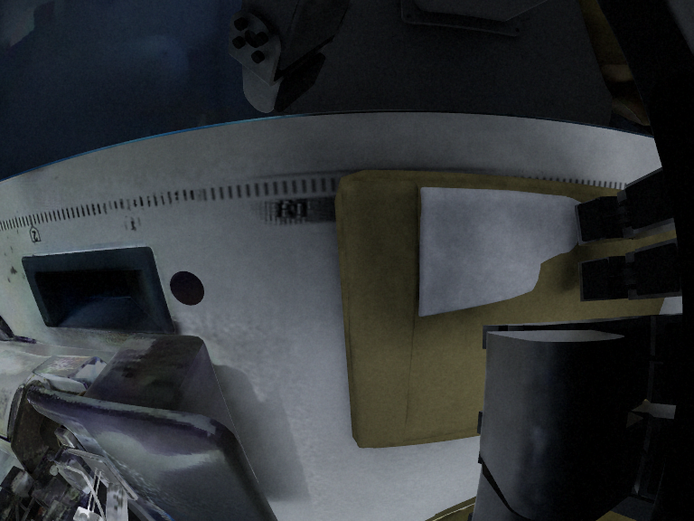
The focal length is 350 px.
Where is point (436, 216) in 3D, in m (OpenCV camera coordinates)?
(0.045, -0.022, 0.169)

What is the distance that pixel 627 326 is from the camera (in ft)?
0.210

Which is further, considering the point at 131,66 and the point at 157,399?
the point at 131,66

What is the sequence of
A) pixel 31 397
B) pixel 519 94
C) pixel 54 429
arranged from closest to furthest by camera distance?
1. pixel 31 397
2. pixel 54 429
3. pixel 519 94

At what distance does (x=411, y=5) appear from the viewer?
369 mm

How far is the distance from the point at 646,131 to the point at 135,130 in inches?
50.27

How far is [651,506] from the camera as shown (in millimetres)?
106

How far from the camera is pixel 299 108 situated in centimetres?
43.6

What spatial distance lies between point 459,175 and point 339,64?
0.335 m

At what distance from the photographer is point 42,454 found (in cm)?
12.9

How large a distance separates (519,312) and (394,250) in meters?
0.092

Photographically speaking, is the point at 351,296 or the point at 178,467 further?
the point at 351,296

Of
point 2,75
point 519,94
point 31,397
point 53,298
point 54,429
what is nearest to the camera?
point 31,397

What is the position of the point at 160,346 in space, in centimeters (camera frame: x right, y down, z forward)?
(-11.5, 5.3, 18.8)

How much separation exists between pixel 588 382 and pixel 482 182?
155mm

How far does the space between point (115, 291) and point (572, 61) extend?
2.249ft

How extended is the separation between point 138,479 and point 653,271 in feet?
0.861

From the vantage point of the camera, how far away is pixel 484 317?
19.5 cm

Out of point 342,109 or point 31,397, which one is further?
point 342,109

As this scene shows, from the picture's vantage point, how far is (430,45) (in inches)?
15.82

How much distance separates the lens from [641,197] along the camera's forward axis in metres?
0.116

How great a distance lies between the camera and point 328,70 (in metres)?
0.416

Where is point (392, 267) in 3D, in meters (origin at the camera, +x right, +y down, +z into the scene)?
(0.024, 0.004, 0.178)
